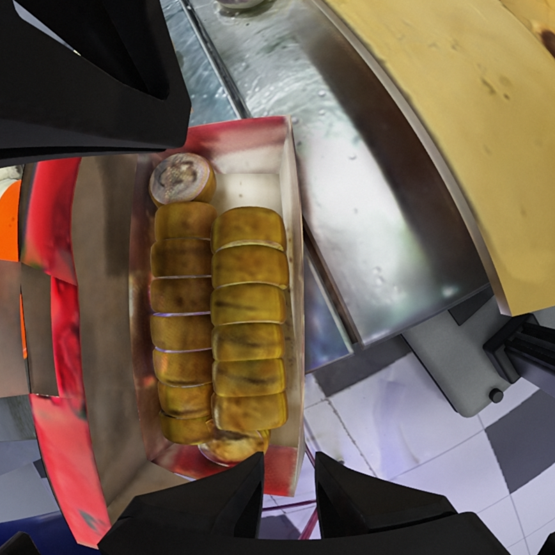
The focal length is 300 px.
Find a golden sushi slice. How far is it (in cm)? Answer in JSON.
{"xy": [240, 337], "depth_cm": 15.1}
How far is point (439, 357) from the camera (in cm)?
71.0
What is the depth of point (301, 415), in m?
0.146
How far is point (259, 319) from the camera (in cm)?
15.1
